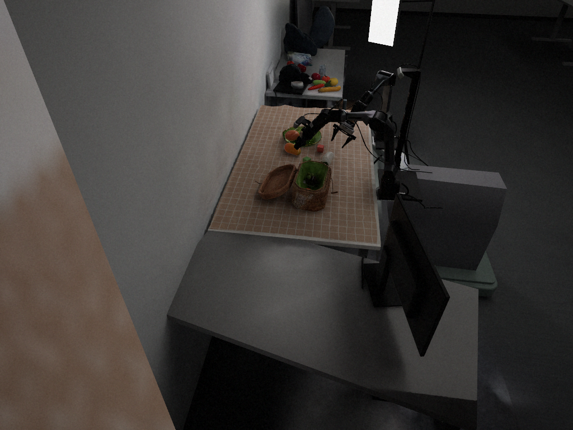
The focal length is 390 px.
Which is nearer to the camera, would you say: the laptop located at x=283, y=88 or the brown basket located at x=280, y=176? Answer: the brown basket
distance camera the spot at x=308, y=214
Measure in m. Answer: 1.88 m
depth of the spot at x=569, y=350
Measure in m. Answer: 2.17 m
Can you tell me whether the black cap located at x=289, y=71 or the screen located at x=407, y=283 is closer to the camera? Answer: the screen
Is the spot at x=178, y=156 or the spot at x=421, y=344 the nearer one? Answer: the spot at x=421, y=344
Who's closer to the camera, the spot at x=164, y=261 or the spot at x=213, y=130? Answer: the spot at x=164, y=261
